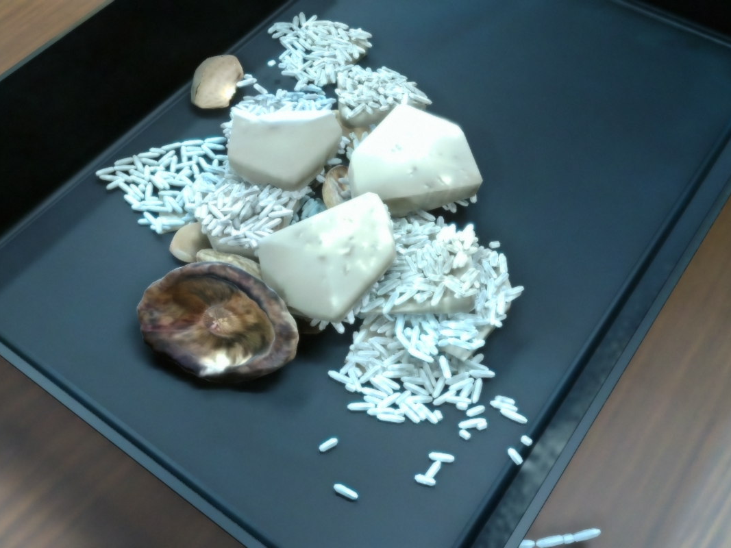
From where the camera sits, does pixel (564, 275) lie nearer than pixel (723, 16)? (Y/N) Y
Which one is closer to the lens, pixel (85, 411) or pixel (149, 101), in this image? pixel (85, 411)
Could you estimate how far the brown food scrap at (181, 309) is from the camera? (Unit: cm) 23.2
